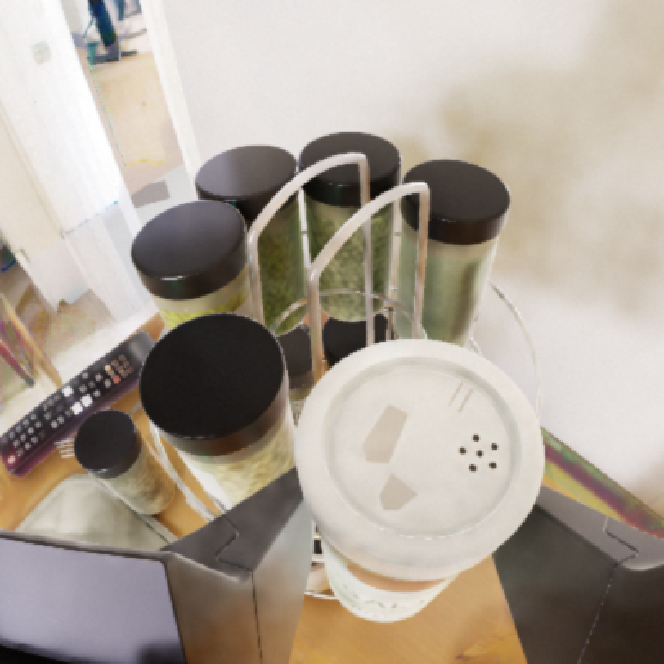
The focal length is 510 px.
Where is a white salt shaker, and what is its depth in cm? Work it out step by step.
Position in the image: (394, 424)
Edges: (318, 534), (511, 380)
Span in the image = √((511 - 318)² + (534 - 380)²) = 247 px
Physical span ≈ 4.2 cm
Distance = focal length × physical span / span in the image = 510 × 4.2 / 247 = 8.7 cm
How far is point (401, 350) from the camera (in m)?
0.088
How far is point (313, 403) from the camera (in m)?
0.083
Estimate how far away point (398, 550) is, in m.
0.070
